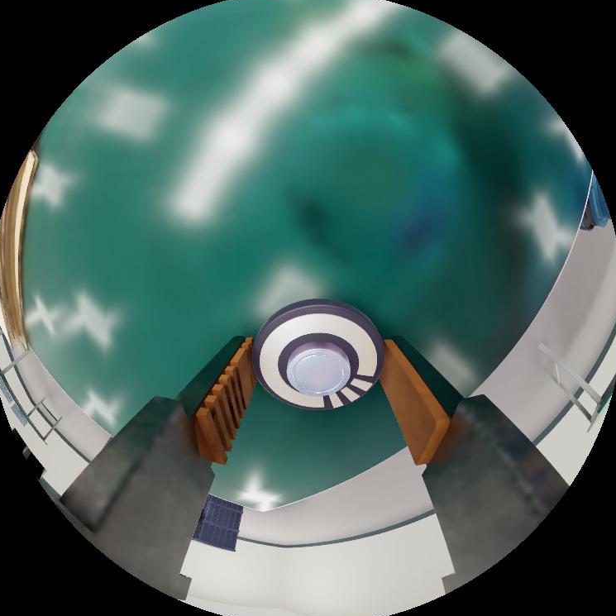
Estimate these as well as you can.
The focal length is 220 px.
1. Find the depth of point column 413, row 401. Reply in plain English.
About 41 millimeters from the camera.
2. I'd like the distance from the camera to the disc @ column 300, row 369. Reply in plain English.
Roughly 62 millimeters.
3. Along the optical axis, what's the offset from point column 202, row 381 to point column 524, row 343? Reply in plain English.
I'd say 927 millimeters.
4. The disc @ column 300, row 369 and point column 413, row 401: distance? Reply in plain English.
It comes to 33 millimeters.
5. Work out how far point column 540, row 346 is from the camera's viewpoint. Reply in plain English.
Roughly 963 millimeters.
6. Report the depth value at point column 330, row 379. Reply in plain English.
Maybe 63 millimeters.
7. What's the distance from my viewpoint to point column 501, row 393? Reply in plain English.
Approximately 1143 millimeters.
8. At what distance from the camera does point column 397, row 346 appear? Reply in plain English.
61 millimeters, roughly.
